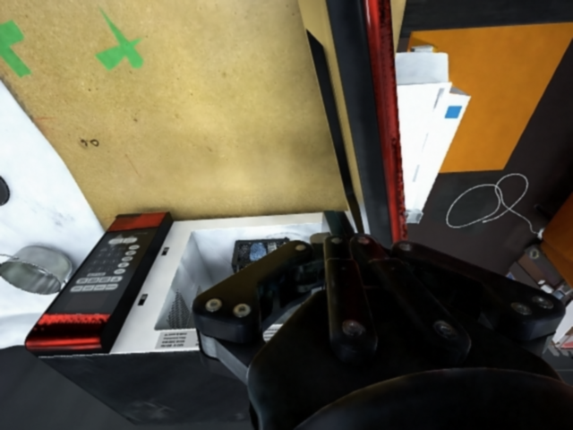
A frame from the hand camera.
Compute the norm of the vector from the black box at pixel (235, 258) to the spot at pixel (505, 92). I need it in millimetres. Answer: around 1310 millimetres
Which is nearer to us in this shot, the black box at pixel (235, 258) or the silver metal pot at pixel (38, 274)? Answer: the black box
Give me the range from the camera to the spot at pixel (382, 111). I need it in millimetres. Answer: around 158 millimetres
